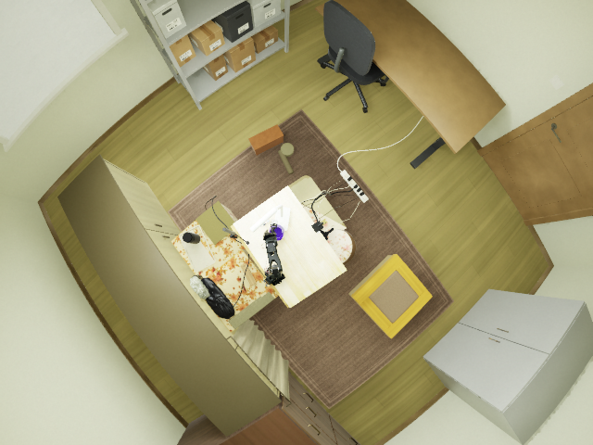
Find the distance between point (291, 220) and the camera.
5.8 feet
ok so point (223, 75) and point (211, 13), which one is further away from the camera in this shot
point (223, 75)
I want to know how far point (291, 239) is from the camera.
5.8 feet
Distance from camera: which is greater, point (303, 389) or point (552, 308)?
point (303, 389)
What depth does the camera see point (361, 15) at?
6.4 feet
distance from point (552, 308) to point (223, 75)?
10.6 feet
